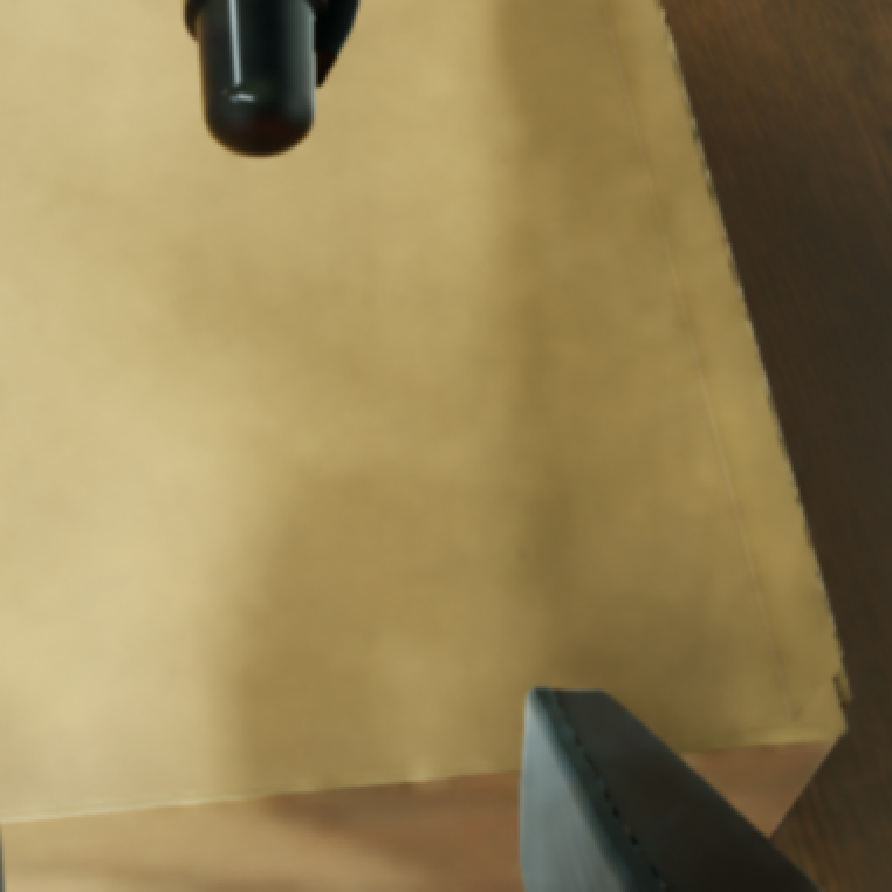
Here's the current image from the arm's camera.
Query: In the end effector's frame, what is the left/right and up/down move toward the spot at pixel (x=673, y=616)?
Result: To center the spot at pixel (x=673, y=616) on the tool axis, the gripper moves 0.036 m right and 0.019 m down.
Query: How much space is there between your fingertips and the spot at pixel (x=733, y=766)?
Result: The spot at pixel (x=733, y=766) is located 0.058 m from the end effector's fingertips.
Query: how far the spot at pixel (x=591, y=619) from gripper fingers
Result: The spot at pixel (x=591, y=619) sits 0.052 m from the gripper's fingertips.
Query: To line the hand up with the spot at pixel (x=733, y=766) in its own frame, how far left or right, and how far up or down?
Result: Aligning the claw with the spot at pixel (x=733, y=766) in the end effector's frame takes 0.040 m right and 0.028 m down.
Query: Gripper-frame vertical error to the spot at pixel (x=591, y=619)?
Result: The up/down offset of the spot at pixel (x=591, y=619) from the tool axis, in gripper coordinates, is 0.019 m down.
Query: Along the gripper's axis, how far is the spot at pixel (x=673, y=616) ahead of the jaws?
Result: To be level with the spot at pixel (x=673, y=616), the gripper must still advance 0.039 m.
